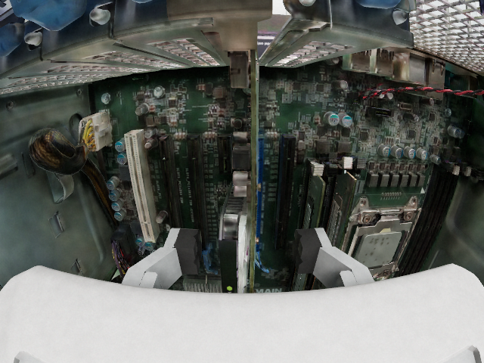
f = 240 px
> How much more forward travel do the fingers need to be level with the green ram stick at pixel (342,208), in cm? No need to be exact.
3 cm
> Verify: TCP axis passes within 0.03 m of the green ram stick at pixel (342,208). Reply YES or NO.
NO
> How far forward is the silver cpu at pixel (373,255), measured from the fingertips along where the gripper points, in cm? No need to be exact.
4 cm
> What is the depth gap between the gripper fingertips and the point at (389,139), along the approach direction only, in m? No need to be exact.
0.05 m
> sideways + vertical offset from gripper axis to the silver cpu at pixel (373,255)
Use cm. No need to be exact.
Right by 12 cm and down by 6 cm
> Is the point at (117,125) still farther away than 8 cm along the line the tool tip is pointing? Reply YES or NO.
NO
